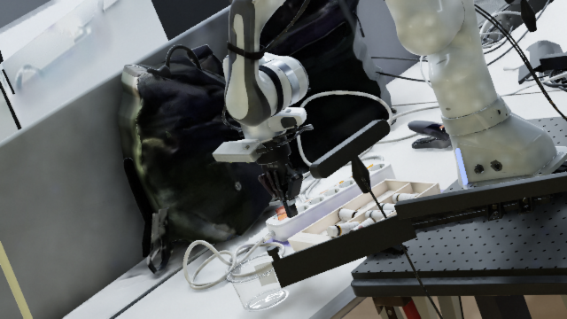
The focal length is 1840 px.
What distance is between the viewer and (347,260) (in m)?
3.176

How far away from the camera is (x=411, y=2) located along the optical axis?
3.329 metres

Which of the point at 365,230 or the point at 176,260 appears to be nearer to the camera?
the point at 365,230

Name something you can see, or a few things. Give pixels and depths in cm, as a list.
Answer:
- black stapler (433, 132): 416.3 cm

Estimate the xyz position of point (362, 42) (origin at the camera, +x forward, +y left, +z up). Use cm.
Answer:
(465.7, -20.0, 29.4)

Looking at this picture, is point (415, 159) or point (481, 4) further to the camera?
point (481, 4)

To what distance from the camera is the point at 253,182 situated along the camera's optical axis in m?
4.112

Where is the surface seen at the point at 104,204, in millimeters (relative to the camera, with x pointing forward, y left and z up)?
(4140, 403, -100)

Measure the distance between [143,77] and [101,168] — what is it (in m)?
0.232

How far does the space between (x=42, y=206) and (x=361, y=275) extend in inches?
35.14

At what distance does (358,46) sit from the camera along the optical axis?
455.3 cm

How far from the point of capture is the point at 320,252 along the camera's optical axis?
3168 millimetres

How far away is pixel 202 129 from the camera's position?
4.091m

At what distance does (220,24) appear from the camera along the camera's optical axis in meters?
4.420

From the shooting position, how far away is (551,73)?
434.1 centimetres

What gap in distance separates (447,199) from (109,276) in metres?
1.263

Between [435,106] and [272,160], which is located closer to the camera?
[272,160]

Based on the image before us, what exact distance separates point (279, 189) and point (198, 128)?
0.426 metres
